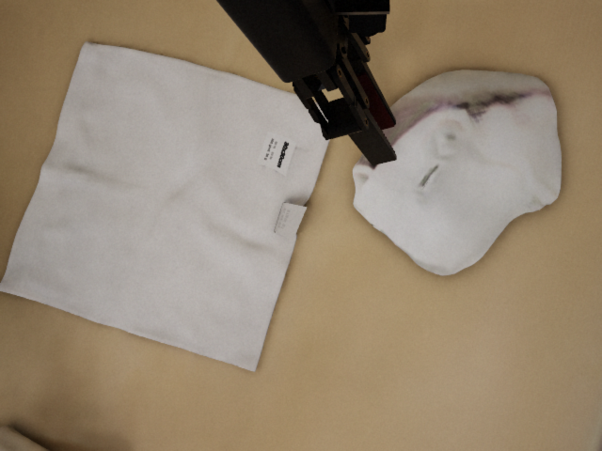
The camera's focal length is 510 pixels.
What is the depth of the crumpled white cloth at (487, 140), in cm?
51.5
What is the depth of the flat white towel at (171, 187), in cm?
56.5
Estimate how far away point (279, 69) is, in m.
0.321
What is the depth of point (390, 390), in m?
0.541
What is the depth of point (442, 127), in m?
0.491
